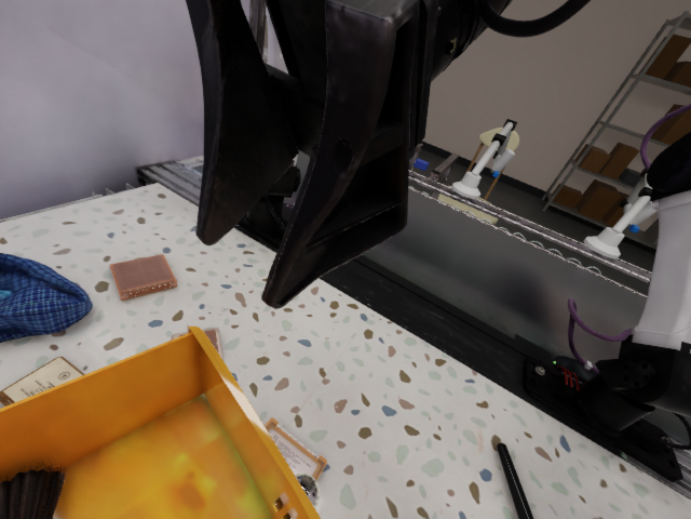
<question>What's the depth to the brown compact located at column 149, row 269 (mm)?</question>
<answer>435</answer>
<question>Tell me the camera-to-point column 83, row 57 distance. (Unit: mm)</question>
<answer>489</answer>
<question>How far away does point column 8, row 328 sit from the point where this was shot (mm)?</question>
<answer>323</answer>
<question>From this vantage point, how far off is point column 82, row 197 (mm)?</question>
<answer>583</answer>
